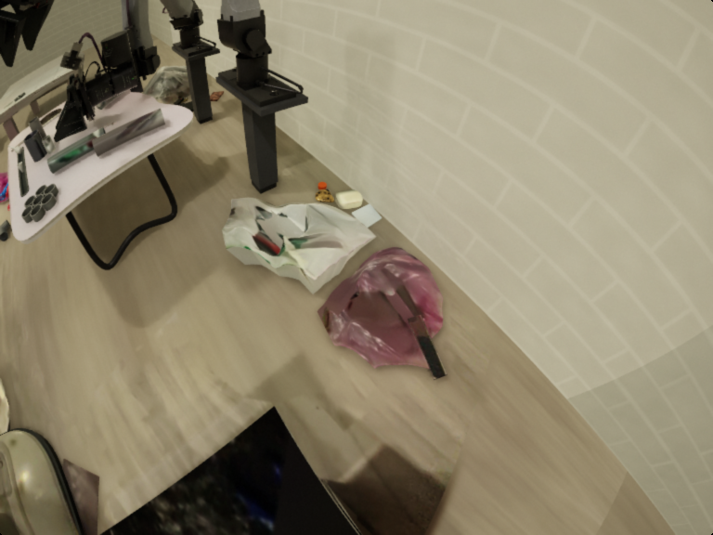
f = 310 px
Is the cream-white block at pixel (343,199) nearer to the point the photo was taken from than the point at (49,192)? Yes or no?
Answer:
no
What distance separates the pipe at pixel (158,118) from the purple-brown paper at pixel (82,480) (millimeters)?
Answer:
666 mm
How far does the purple plastic bag at pixel (377,304) lie from the point of view of this shot (millimeters)?
Answer:
559 mm
Check whether the distance from the camera to the pipe at pixel (158,118) is below 600 mm. Yes or no?
Answer:
yes
What's the camera depth reading for the purple-brown paper at pixel (82,480) (millimeters)?
Answer:
290 mm
